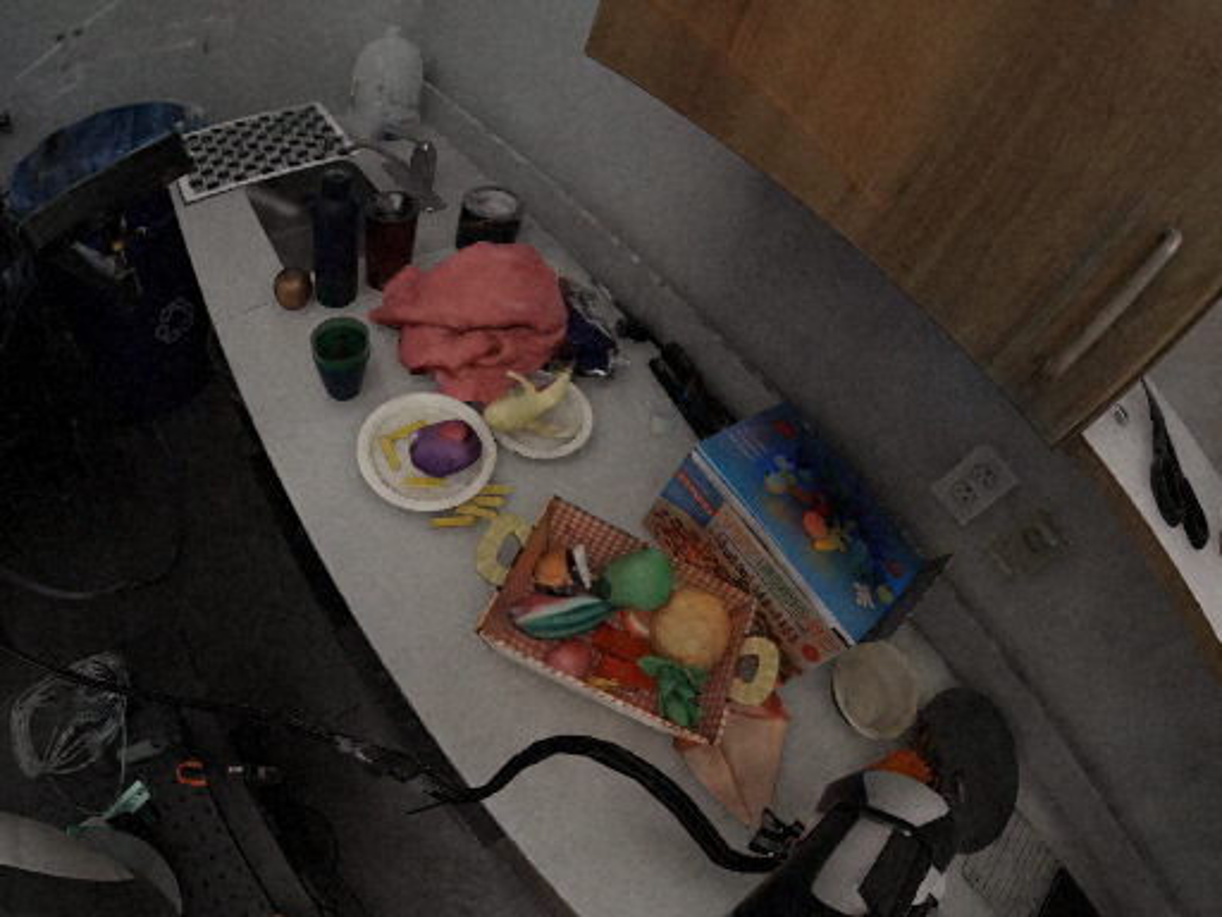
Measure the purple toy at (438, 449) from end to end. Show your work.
Actual size: about 8.8 cm
Edge pixels: (410, 458), (479, 438)
Size in pixels = sqrt((479 - 410)^2 + (458 - 438)^2) = 72 px
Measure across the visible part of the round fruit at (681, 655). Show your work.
Actual size: about 6.8 cm
Edge pixels: (651, 644), (712, 666)
Size in pixels = sqrt((712 - 651)^2 + (666 - 644)^2) = 65 px
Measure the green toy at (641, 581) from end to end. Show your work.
Actual size: about 8.1 cm
Edge pixels: (600, 599), (670, 569)
Size in pixels = sqrt((670 - 600)^2 + (599 - 569)^2) = 76 px
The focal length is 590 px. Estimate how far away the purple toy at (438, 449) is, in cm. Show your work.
Depth = focal length * actual size / size in pixels = 590 * 8.8 / 72 = 72.1 cm
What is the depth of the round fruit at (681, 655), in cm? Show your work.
Depth = focal length * actual size / size in pixels = 590 * 6.8 / 65 = 61.7 cm
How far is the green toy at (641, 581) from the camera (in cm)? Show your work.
Depth = focal length * actual size / size in pixels = 590 * 8.1 / 76 = 62.9 cm
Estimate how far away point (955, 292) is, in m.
0.289
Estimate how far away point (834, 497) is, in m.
0.657
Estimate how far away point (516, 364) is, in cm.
82.7
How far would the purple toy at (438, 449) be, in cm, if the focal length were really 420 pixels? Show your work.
Depth = focal length * actual size / size in pixels = 420 * 8.8 / 72 = 51.3 cm
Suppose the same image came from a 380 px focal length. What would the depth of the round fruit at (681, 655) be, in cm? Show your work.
Depth = focal length * actual size / size in pixels = 380 * 6.8 / 65 = 39.8 cm
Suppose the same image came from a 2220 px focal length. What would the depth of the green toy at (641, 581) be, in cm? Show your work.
Depth = focal length * actual size / size in pixels = 2220 * 8.1 / 76 = 236.6 cm
